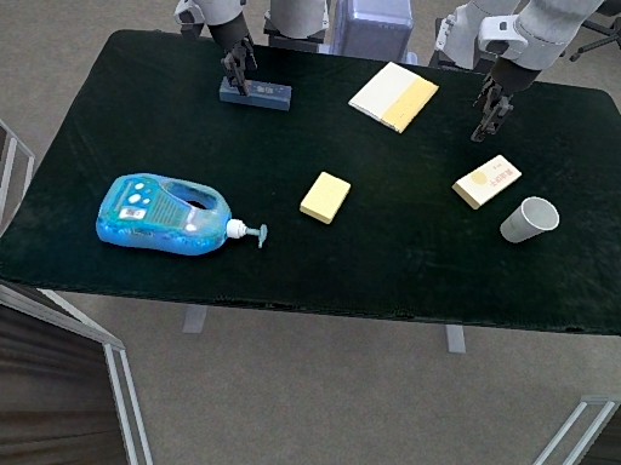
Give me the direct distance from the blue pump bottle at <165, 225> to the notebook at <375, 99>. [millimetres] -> Roughly 598 mm.
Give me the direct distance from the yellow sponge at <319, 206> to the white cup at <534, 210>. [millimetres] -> Roughly 440 mm.
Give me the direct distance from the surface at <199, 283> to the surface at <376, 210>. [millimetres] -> Roughly 387 mm.
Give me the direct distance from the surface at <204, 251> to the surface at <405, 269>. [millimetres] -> Roughly 386 mm.
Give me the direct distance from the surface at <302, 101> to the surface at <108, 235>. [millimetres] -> Roughly 539 mm.
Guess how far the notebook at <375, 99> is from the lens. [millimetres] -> Estimated at 879 mm.
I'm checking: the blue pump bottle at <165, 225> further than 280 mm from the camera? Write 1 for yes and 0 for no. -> 1
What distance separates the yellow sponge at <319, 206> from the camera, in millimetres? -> 698 mm or so.
